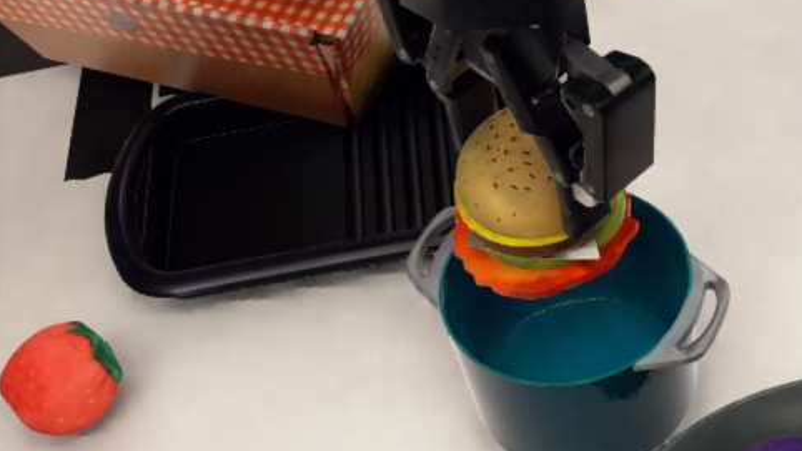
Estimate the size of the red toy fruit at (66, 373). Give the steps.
Actual span: about 5.5 cm
Edge pixels: (20, 420), (103, 337)
Apparent span = sqrt((103 - 20)^2 + (420 - 337)^2) = 117 px
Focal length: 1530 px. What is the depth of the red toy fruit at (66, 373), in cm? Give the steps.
Depth = focal length * actual span / apparent span = 1530 * 5.5 / 117 = 71.9 cm
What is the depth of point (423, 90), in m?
0.894
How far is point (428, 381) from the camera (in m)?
0.753
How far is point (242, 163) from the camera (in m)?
0.879
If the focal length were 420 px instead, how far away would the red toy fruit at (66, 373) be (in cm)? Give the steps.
Depth = focal length * actual span / apparent span = 420 * 5.5 / 117 = 19.7 cm
